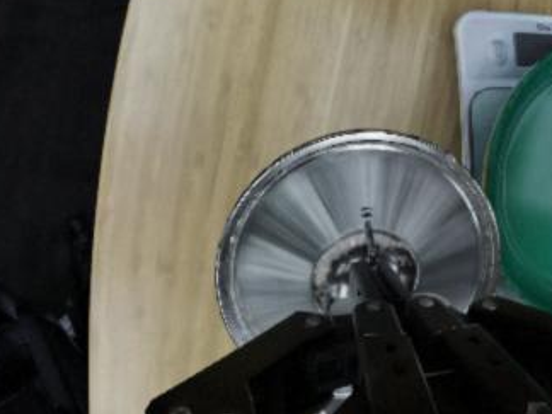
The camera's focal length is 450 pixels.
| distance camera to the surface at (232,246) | 0.17 meters |
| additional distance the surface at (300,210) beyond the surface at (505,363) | 0.09 meters |
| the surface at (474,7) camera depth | 0.25 meters |
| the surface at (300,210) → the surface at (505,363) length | 0.10 meters |
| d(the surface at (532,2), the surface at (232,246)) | 0.26 meters |
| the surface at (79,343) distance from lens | 1.06 meters |
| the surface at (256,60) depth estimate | 0.26 meters |
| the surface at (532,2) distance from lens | 0.25 meters |
